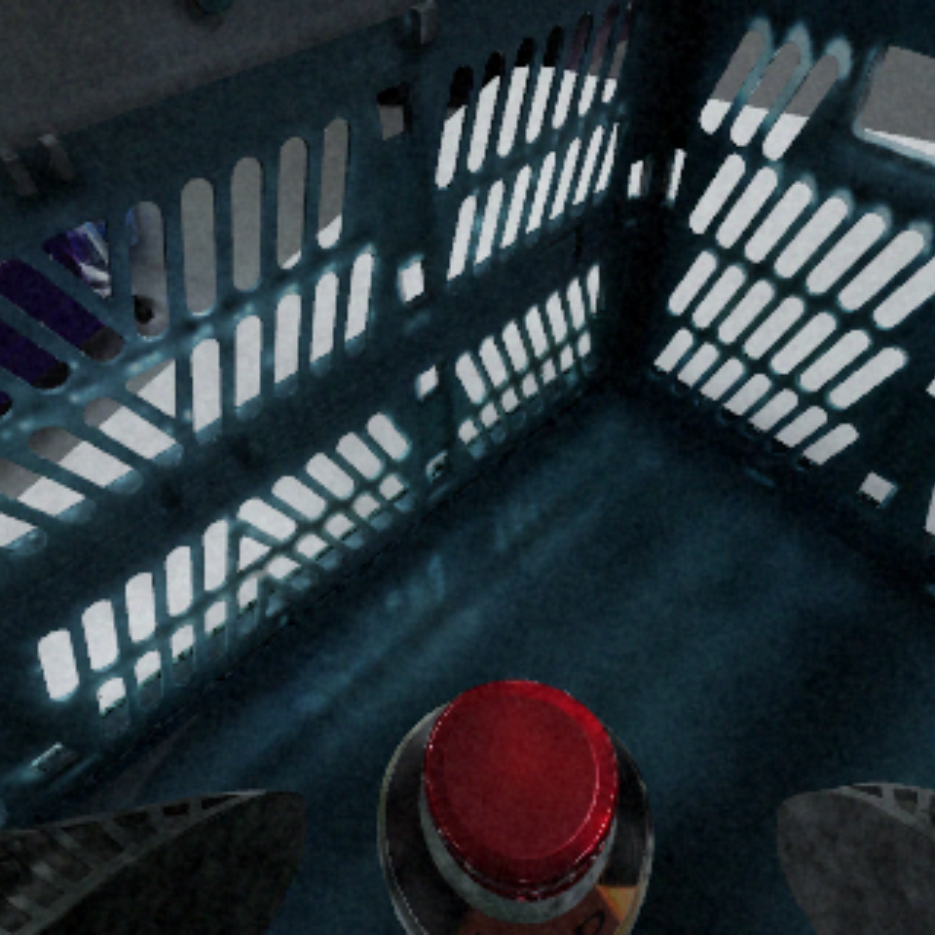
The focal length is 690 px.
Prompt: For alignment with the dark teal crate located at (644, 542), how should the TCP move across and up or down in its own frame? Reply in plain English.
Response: To line the gripper up with the dark teal crate located at (644, 542) in its own frame, it should move 0.063 m right and 0.021 m up.

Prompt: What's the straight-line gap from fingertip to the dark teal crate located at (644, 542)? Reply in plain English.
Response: My estimate: 0.230 m.

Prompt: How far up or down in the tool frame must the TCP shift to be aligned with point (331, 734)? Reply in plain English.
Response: The gripper's vertical error to point (331, 734), expressed in its own frame, is 0.048 m down.

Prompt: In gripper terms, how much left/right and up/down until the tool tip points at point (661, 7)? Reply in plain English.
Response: 0.052 m right and 0.208 m up in the gripper frame.

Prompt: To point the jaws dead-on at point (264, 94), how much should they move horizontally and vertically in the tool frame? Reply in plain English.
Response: Move 0.056 m left and 0.131 m up.

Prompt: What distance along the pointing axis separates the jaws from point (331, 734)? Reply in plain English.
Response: Around 0.171 m to go.

